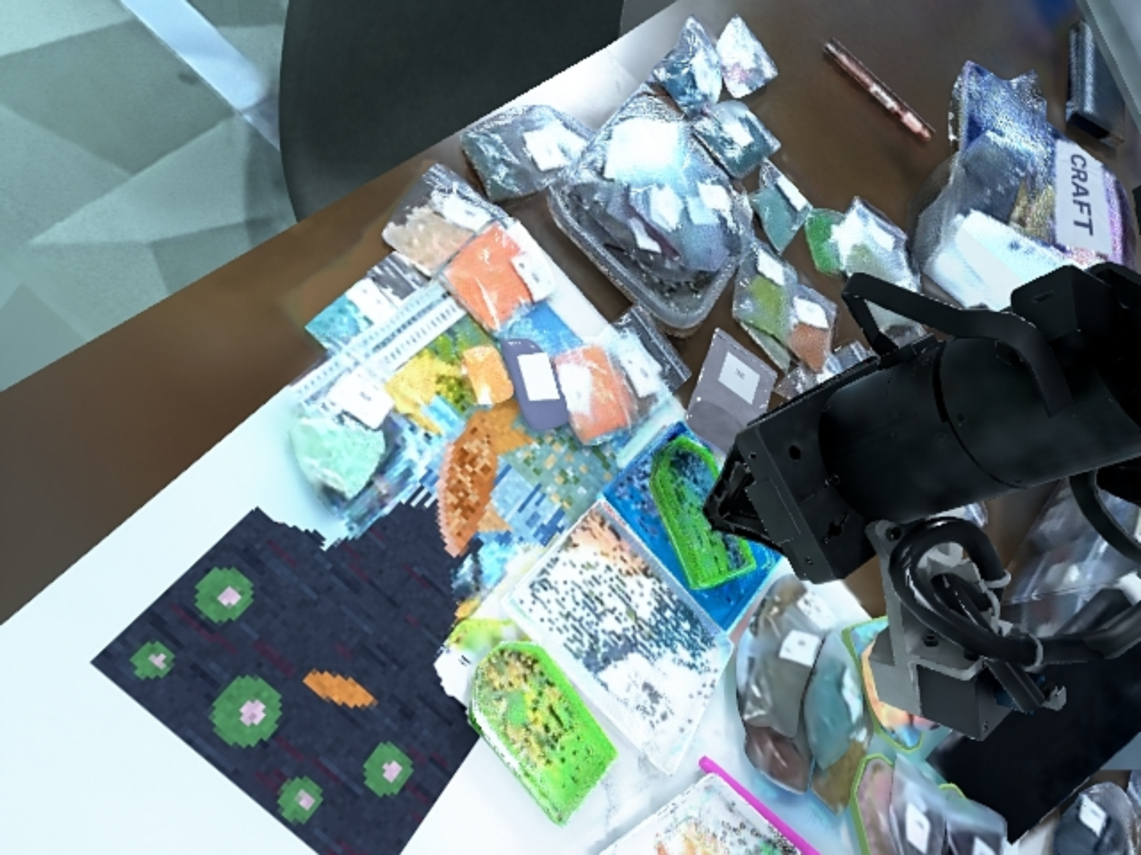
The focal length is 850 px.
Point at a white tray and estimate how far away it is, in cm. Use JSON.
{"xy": [665, 654], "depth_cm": 45.0}
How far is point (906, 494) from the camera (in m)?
0.296
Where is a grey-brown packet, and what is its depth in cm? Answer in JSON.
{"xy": [785, 647], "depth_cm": 48.1}
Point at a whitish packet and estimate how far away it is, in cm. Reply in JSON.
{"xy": [747, 63], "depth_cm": 67.0}
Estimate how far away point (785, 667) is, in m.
0.476
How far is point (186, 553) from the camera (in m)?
0.358
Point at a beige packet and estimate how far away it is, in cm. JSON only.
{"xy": [448, 227], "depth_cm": 47.8}
